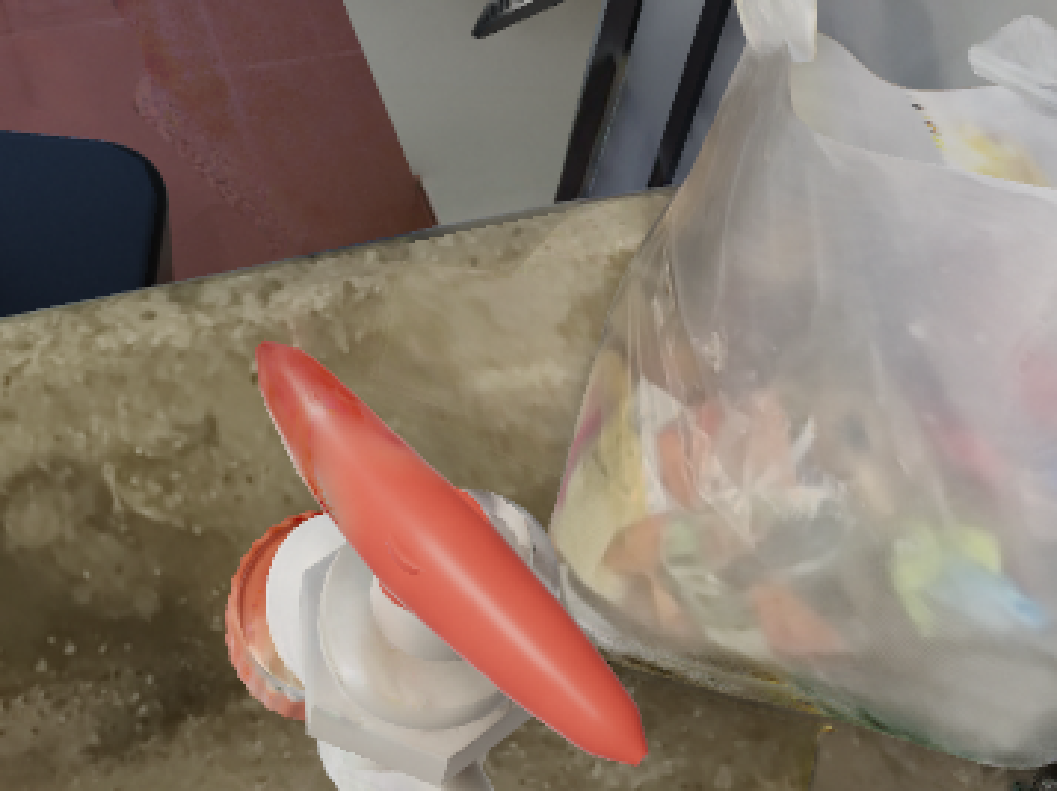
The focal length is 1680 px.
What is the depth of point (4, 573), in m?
0.771
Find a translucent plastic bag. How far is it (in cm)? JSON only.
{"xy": [931, 383], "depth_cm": 66.6}
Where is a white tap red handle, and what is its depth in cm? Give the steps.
Pixel: (418, 570)
Edge pixels: (258, 343), (608, 761)
Size in pixels = sqrt((608 - 258)^2 + (761 - 343)^2) = 545 px
Physical size: about 6.1 cm
Distance from the camera = focal length * physical size / size in pixels = 1680 * 6.1 / 545 = 18.8 cm
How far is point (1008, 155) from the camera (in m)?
0.805
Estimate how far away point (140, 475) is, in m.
0.776
